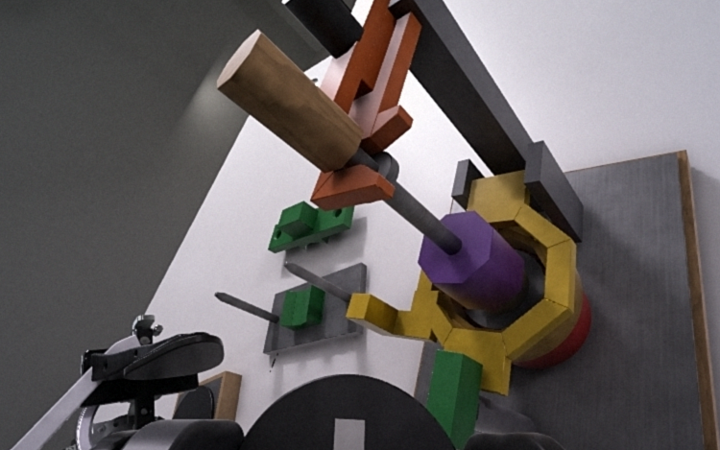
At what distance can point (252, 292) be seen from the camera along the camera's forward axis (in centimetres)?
50.3

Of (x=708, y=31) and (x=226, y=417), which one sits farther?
(x=226, y=417)

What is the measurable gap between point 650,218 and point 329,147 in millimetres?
196

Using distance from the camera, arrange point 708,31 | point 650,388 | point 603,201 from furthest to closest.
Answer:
point 708,31 → point 603,201 → point 650,388

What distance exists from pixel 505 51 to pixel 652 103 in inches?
6.75

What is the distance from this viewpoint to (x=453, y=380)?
6.04 inches

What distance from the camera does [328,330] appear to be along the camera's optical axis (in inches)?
13.93

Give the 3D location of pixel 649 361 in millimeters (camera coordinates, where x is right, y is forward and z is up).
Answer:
(137, 183, -65)

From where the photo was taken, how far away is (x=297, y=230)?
17.20 inches

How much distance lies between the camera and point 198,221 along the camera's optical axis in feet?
2.643

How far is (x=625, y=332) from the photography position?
0.194 metres

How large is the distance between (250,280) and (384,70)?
1.431 feet

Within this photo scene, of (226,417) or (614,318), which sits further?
(226,417)

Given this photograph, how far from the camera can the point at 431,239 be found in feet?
0.527

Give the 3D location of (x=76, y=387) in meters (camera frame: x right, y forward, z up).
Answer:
(-0.151, 0.194, -0.086)

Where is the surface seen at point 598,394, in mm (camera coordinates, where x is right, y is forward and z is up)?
(117, 189, -84)

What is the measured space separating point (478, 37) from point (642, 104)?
226 millimetres

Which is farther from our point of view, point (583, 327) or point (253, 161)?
point (253, 161)

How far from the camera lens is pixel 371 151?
133 millimetres

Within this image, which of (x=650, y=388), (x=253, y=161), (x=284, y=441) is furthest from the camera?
(x=253, y=161)

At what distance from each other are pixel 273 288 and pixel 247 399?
0.130m

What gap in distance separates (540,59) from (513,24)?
8.1 centimetres

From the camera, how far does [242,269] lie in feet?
1.821
